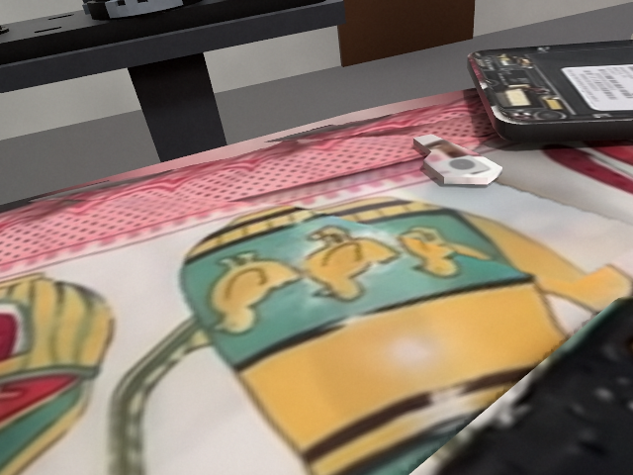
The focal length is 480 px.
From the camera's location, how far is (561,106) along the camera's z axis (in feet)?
0.459

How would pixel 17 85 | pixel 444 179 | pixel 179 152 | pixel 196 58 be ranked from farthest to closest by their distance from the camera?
1. pixel 179 152
2. pixel 196 58
3. pixel 17 85
4. pixel 444 179

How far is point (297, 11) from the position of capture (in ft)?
0.870

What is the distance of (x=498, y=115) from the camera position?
0.137m

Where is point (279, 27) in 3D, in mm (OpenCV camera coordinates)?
(-21, -117, 267)

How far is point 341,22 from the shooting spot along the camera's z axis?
274 millimetres

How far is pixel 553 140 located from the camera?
134mm

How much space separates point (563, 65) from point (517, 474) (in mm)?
152

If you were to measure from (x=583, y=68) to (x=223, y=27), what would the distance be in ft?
0.592

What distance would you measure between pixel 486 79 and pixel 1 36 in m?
0.256

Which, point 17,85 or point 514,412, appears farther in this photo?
point 17,85

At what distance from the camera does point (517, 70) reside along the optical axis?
0.168m

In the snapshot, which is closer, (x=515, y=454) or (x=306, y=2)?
(x=515, y=454)

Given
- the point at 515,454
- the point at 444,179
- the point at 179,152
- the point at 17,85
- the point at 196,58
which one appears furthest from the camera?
the point at 179,152

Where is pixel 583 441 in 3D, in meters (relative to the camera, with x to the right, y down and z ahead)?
(0.035, 0.027, 0.063)

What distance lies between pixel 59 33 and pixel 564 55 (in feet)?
0.782

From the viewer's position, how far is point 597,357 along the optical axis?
74mm

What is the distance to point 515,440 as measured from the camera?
0.064 meters

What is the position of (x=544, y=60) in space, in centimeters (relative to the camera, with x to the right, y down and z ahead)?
(8.2, -6.4, 17.3)

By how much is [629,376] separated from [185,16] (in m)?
0.262

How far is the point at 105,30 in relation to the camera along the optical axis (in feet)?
0.829
